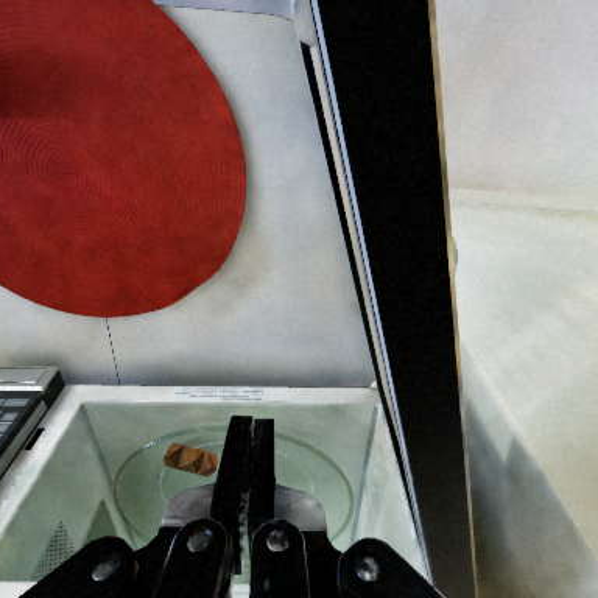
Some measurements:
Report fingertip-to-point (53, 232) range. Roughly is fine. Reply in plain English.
43 centimetres, roughly.
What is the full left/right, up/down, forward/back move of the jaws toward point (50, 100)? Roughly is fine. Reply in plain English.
Move 22 centimetres to the left, 12 centimetres up and 32 centimetres forward.
